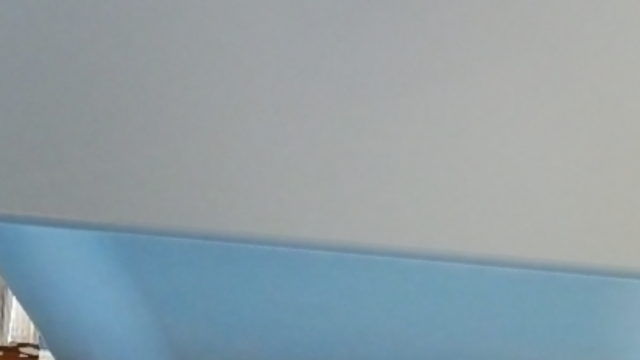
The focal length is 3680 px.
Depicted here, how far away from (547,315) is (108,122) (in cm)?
20.3

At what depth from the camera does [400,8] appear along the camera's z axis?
1.436 metres

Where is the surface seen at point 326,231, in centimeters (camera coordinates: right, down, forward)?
(0.2, 2.0, 141.6)

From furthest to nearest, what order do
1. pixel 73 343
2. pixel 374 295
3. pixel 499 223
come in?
pixel 73 343 → pixel 374 295 → pixel 499 223

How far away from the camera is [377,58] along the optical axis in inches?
56.36

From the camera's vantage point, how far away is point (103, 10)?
1.446 metres

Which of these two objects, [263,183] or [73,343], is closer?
[263,183]

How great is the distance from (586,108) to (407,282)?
4.40 inches

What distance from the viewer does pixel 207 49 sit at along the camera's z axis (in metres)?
1.438

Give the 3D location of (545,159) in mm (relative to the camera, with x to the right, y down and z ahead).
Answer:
(87, -8, 1416)

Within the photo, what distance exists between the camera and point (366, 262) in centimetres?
145.2

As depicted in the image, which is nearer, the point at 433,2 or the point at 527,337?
the point at 433,2

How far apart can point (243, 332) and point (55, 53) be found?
0.662ft

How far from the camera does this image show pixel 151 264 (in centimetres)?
149.4

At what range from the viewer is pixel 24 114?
4.716 feet

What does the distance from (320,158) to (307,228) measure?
28 mm

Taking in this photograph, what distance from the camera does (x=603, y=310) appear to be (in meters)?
1.483

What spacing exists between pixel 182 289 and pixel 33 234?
0.072 m

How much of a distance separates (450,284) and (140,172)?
136mm

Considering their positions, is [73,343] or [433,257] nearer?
[433,257]

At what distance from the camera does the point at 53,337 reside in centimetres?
167.6

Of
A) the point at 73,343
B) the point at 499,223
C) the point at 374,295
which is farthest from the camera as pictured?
the point at 73,343

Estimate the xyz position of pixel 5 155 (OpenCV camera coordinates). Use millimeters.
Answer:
(-122, -10, 1434)
